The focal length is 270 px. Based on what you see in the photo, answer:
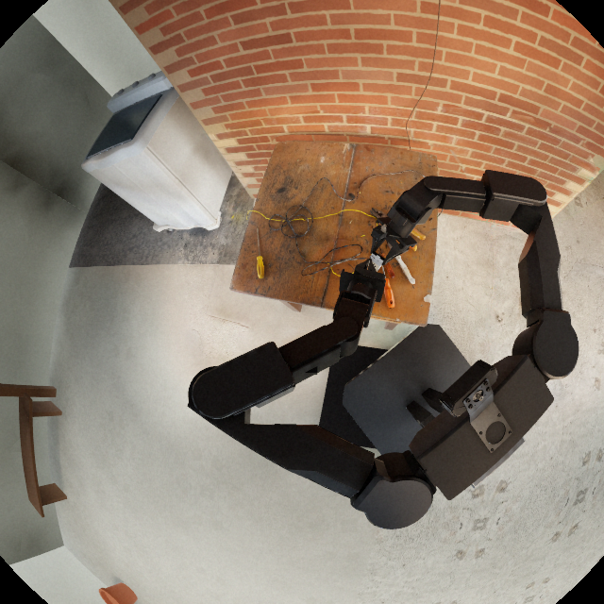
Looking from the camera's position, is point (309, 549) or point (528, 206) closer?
point (528, 206)

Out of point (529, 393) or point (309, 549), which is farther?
point (309, 549)

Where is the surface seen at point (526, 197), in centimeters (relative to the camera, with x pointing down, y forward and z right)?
(-23.2, 42.8, 49.9)

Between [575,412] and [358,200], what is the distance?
202.0 cm

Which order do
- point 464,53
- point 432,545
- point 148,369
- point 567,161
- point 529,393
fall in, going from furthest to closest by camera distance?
point 148,369 > point 432,545 > point 567,161 > point 464,53 > point 529,393

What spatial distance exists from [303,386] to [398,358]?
1.940 feet

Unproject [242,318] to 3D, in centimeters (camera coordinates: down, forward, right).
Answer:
(10.5, 168.9, -37.9)

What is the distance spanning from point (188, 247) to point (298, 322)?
103.5 centimetres

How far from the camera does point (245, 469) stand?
1.473 meters

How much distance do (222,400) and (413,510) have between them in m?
0.376

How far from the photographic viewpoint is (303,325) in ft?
5.252

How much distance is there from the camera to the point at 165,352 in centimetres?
175.8

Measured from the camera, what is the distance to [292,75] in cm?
81.4

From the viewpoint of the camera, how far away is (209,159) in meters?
1.619

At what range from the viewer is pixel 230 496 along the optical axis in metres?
1.446

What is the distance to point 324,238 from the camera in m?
0.923

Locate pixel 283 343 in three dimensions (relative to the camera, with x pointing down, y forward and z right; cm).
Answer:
(24.4, 160.2, -10.9)

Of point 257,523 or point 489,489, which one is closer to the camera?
point 489,489

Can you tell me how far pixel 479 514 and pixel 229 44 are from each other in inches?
108.52

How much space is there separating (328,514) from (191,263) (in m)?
1.947

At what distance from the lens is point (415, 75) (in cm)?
68.9

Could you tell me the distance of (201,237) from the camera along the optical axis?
74.68 inches

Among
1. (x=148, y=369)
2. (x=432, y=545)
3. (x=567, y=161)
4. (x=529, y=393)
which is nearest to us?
(x=529, y=393)
